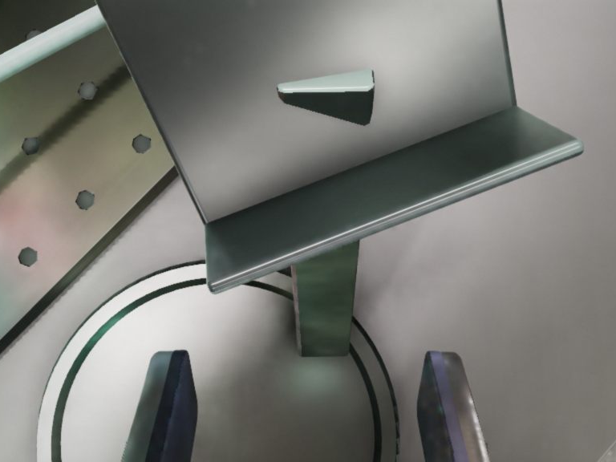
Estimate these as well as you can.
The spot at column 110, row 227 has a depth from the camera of 187 mm.
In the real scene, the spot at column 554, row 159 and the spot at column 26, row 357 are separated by 177 mm, point to point.
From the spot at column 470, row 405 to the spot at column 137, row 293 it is 114 mm.
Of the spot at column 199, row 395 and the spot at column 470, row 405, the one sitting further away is the spot at column 199, row 395.
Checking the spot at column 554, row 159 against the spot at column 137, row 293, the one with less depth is the spot at column 554, row 159.
